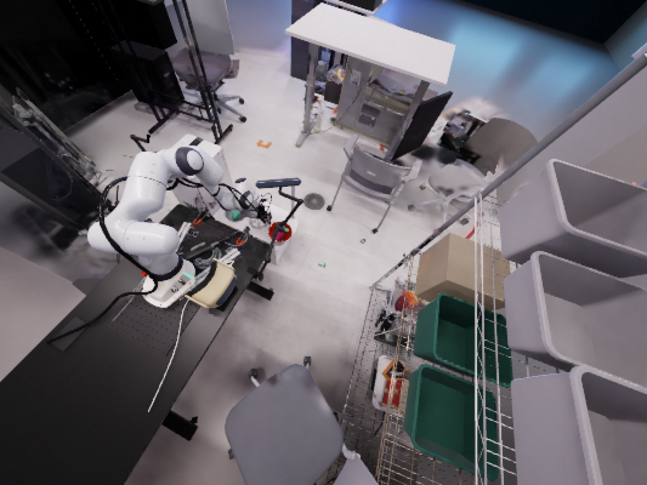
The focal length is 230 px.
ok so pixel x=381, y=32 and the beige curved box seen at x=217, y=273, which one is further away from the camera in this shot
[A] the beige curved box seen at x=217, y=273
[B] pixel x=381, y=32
B
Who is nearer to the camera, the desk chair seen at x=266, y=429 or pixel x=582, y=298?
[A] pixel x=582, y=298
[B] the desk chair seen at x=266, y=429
A
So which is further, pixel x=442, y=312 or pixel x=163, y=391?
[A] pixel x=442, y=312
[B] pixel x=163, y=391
A
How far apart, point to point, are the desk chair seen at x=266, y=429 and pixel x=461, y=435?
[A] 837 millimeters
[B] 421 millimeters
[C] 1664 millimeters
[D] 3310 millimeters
A
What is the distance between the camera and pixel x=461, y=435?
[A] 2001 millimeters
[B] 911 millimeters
B
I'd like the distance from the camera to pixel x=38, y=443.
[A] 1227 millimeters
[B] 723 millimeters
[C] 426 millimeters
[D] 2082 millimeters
B
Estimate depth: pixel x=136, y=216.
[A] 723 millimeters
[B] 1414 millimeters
A
